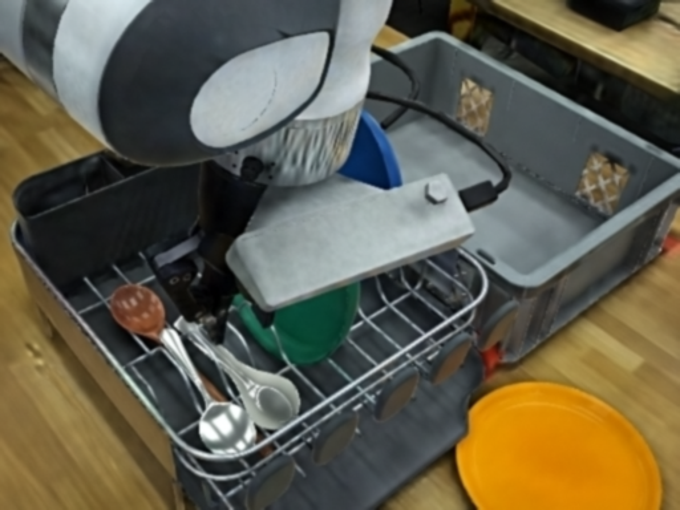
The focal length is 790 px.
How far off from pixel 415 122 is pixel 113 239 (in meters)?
0.491

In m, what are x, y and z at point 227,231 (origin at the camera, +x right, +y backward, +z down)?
(-0.064, -0.449, -0.013)

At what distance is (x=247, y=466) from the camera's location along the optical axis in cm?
62.6

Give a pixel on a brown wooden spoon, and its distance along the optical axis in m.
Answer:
[137, 312], 0.744 m

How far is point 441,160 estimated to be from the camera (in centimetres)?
103.5

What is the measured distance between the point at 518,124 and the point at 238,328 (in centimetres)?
45.7

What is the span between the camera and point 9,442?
0.696 metres

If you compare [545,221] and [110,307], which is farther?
[545,221]

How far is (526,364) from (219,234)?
1.426ft

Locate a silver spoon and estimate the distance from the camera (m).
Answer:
(223,432), 0.649 m

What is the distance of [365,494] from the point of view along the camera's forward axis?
0.651m

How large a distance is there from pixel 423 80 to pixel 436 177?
0.661m

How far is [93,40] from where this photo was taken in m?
0.267

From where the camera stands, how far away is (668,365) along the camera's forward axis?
79.7 centimetres

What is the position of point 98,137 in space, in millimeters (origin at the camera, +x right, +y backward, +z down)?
(-90, -295, -44)

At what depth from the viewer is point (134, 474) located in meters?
0.678

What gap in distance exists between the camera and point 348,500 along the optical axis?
2.121ft

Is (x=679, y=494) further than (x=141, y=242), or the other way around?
(x=141, y=242)

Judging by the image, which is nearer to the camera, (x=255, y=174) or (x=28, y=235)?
(x=255, y=174)
